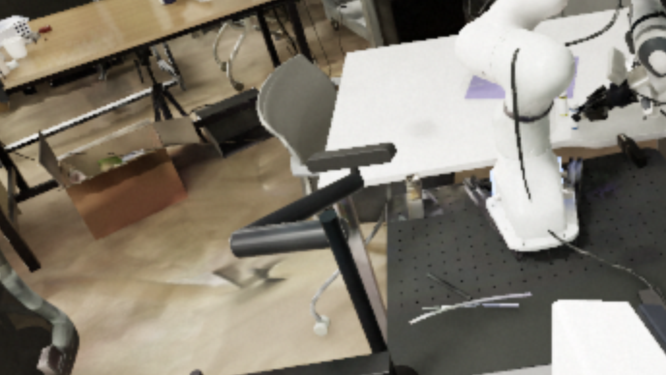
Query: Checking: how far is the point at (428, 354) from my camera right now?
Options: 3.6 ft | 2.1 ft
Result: 3.6 ft
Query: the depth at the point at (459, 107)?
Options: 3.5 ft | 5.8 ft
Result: 5.8 ft
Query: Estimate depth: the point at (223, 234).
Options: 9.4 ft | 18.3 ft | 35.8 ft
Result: 9.4 ft
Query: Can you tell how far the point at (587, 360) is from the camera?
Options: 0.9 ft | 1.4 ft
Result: 0.9 ft
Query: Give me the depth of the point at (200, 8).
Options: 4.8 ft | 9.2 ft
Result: 9.2 ft
